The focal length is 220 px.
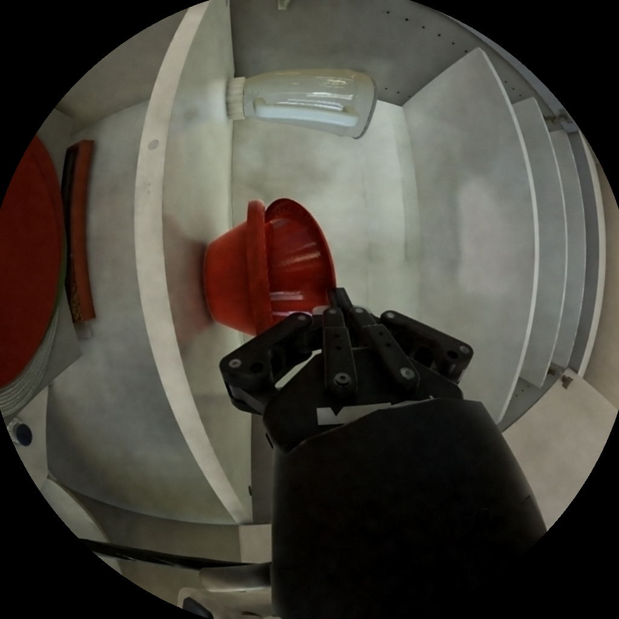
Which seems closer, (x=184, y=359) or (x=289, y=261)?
(x=184, y=359)

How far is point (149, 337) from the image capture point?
0.11m

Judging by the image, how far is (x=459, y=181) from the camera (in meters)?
0.29

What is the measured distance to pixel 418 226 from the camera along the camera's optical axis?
438 millimetres

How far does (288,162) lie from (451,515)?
0.46m

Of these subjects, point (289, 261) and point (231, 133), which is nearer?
point (289, 261)

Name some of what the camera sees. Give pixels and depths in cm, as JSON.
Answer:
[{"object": "round woven place mat", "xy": [56, 315], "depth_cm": 23.3}, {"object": "green place mat", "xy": [62, 271], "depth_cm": 24.8}, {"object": "blender jar", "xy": [280, 103], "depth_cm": 22.8}]

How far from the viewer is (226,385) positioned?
0.10m

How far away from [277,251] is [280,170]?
0.922 ft

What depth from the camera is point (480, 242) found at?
0.28 metres

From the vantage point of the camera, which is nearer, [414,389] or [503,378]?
[414,389]

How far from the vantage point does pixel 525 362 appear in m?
0.34

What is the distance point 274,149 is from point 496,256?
1.400ft

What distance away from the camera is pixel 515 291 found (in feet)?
0.74

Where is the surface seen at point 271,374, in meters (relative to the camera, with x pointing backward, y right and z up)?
(-0.088, -0.015, -0.027)

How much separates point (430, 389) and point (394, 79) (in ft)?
1.83

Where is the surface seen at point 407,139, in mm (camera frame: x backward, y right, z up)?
(-385, 229, 398)

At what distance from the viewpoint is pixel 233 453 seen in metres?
0.18
